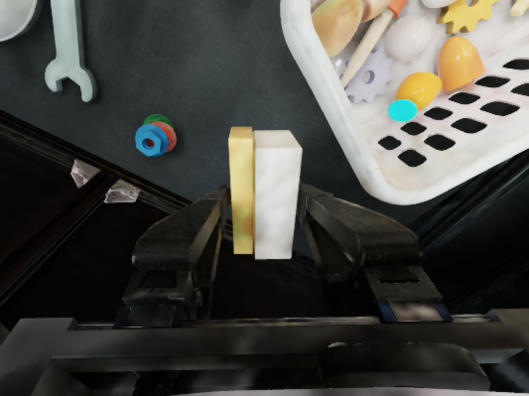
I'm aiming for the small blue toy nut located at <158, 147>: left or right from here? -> left
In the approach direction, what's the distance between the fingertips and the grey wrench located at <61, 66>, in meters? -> around 0.14 meters
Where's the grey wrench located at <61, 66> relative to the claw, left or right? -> left
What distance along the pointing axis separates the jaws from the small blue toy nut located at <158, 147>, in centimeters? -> around 10 centimeters
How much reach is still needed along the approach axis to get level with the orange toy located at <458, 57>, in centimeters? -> around 13 centimeters
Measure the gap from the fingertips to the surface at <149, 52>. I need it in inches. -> around 8 inches
